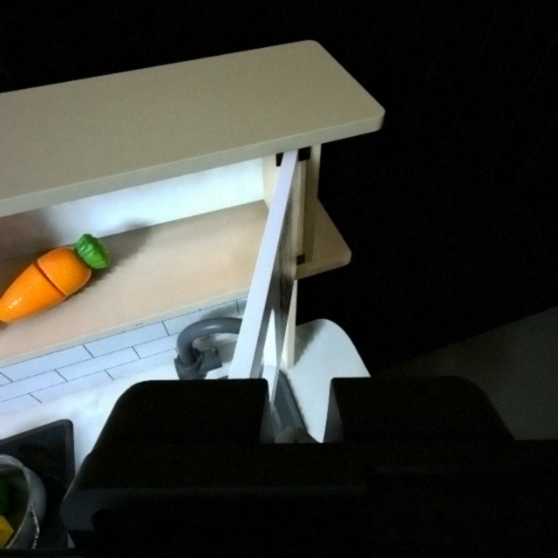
Looking at this photo, what's the depth of the metal pot seen at [29, 498]?
Answer: approximately 424 millimetres
In this photo, does the microwave door seen at [280, 243] lie less than 100 millimetres from the point the shot was taken from?
Answer: no
Determine the distance from the metal pot seen at [29, 498] to point [119, 227].
Answer: approximately 316 millimetres
